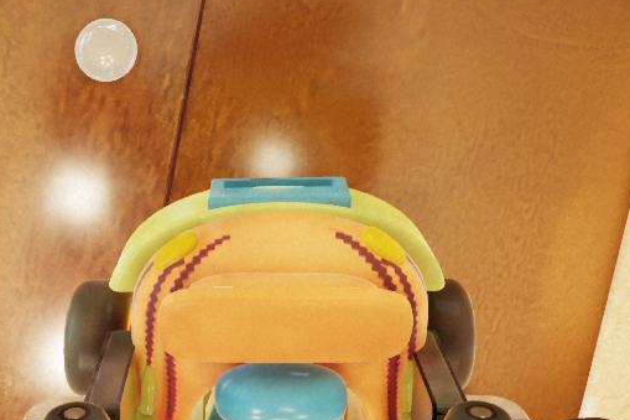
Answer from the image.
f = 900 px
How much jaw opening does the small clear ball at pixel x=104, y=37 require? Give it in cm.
1.9 cm.
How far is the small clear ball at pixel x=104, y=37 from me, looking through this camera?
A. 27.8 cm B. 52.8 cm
A.
